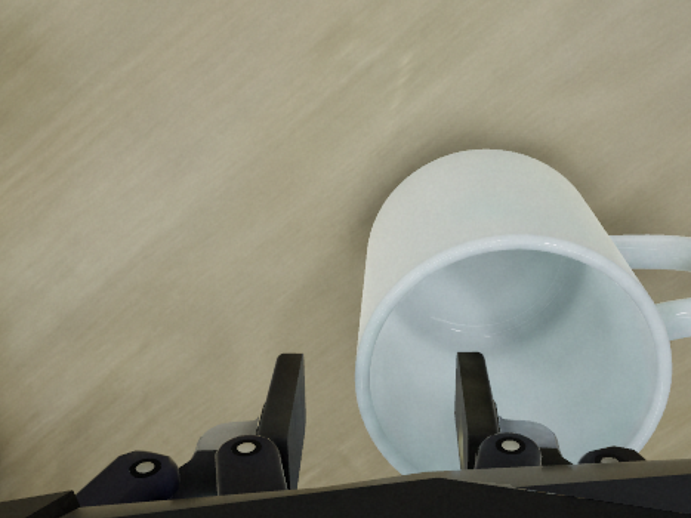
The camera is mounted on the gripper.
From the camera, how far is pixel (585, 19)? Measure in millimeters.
261 mm
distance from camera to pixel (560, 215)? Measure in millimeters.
213 mm
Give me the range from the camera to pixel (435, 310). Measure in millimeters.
295 mm
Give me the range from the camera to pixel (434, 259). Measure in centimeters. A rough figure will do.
20 cm
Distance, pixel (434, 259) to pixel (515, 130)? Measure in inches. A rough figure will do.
4 in
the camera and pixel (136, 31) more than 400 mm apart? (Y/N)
N
